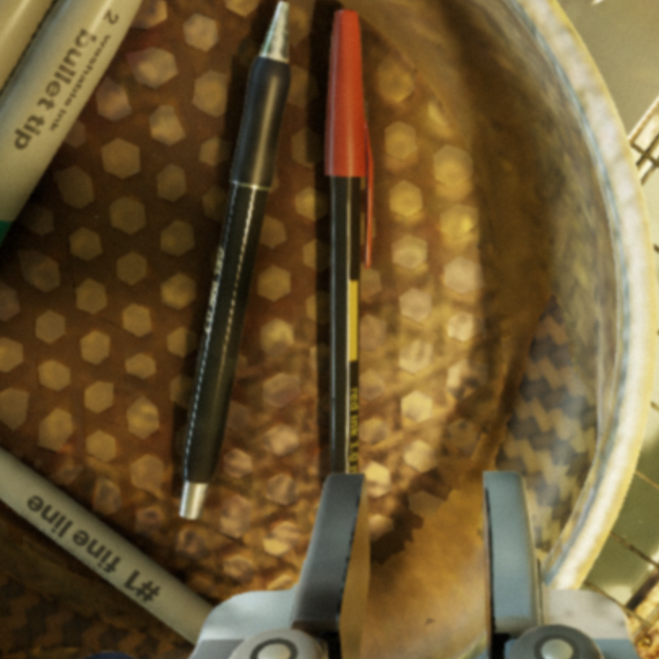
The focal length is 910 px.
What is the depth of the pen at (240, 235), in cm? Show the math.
Actual size ≈ 14.4 cm
Endpoints: (189, 519), (284, 1)
Apparent size = √((284 - 189)² + (519 - 1)²) = 527 px
Depth = focal length × actual size / apparent size = 910 × 14.4 / 527 = 24.9 cm
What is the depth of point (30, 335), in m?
0.261
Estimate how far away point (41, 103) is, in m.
0.232
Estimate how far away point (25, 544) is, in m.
0.274
